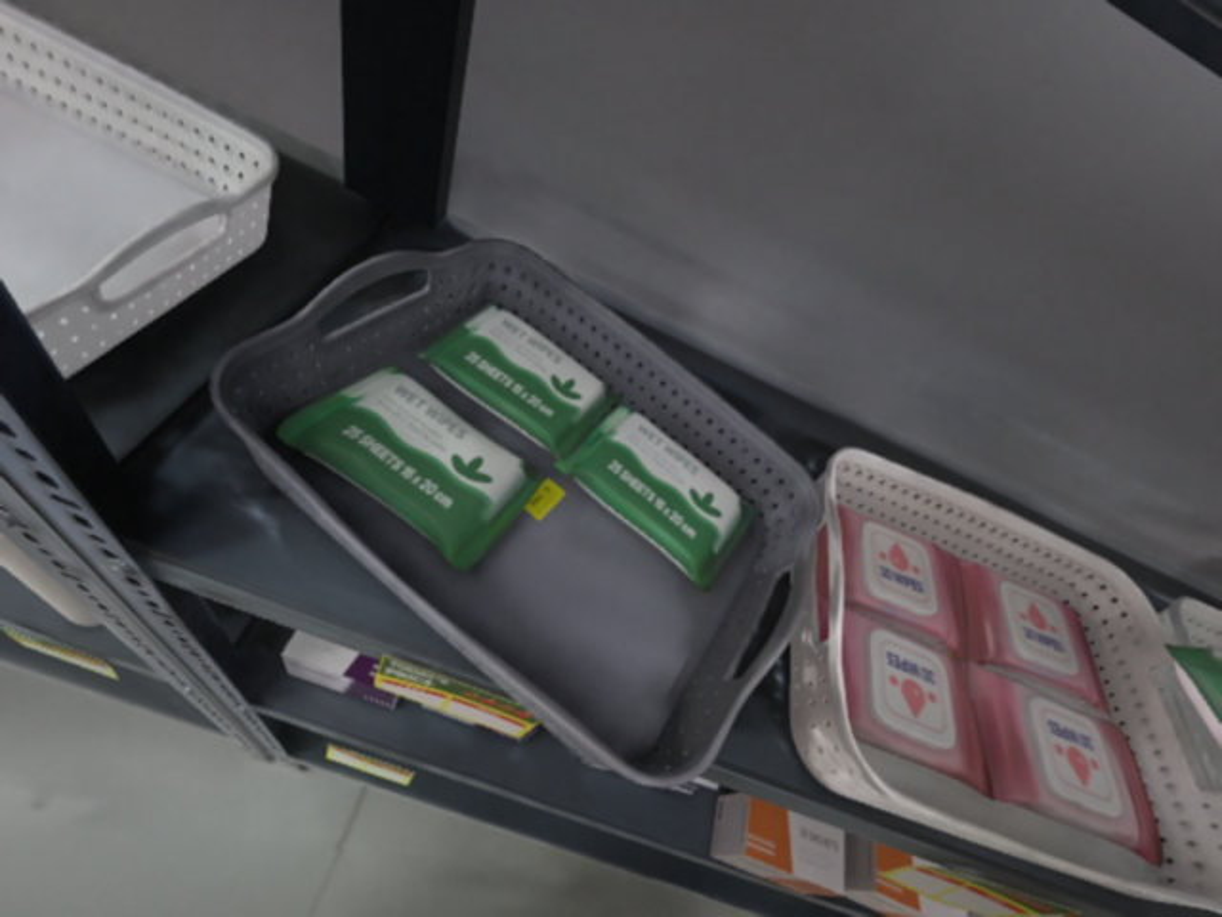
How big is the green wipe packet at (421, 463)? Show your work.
Real span ~ 14.8 cm
Edge pixels: (328, 394), (507, 527)
Span in the image = sqrt((507 - 328)**2 + (527 - 394)**2) = 223 px
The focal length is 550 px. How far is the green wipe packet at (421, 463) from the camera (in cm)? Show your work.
Distance from the camera = focal length * real span / span in the image = 550 * 14.8 / 223 = 36.5 cm
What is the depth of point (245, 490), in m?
0.330
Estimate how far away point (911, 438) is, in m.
0.617
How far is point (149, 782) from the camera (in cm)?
87.1
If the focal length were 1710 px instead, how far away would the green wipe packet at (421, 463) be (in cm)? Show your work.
Distance from the camera = focal length * real span / span in the image = 1710 * 14.8 / 223 = 113.5 cm
